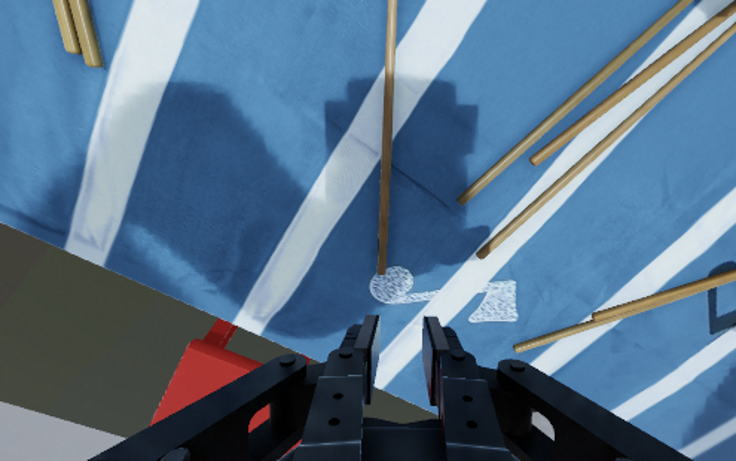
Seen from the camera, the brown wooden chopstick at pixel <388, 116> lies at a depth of 20 centimeters.
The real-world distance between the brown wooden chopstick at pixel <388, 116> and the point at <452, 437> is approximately 18 centimeters.
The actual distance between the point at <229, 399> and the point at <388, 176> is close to 17 centimeters.
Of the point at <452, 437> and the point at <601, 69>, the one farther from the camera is the point at <601, 69>.
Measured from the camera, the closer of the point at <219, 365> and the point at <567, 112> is the point at <567, 112>.
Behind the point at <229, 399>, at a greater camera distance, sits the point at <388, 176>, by 13 centimeters.
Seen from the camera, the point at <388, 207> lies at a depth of 23 centimeters.
